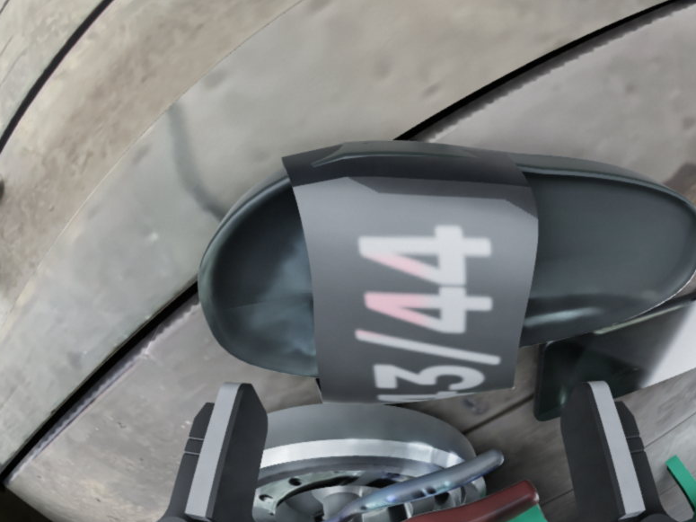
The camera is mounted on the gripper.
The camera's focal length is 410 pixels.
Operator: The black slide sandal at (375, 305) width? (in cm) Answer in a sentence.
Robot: The width of the black slide sandal at (375, 305) is 8.6 cm.
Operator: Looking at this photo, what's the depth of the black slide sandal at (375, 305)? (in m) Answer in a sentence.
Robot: The black slide sandal at (375, 305) sits 0.118 m from the camera.
